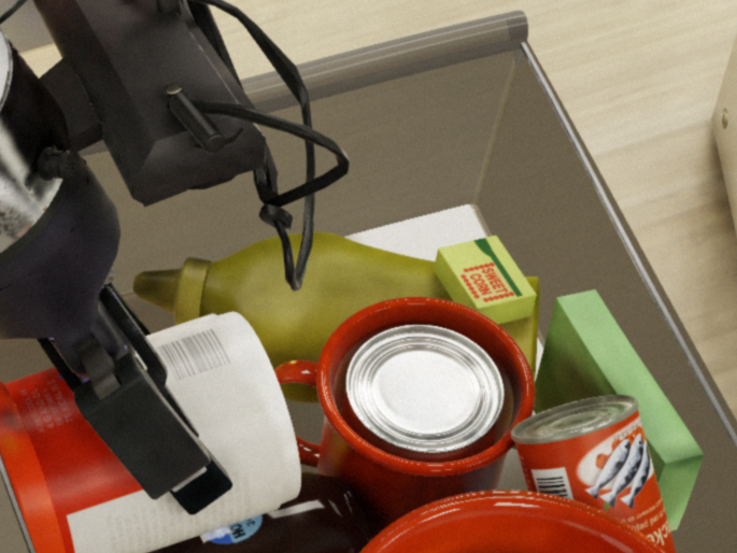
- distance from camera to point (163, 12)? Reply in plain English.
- Somewhere near 102.2 cm.
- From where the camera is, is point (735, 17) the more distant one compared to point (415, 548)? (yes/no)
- Yes
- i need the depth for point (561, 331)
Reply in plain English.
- I'd say 121.0 cm.
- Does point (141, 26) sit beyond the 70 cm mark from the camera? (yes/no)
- Yes
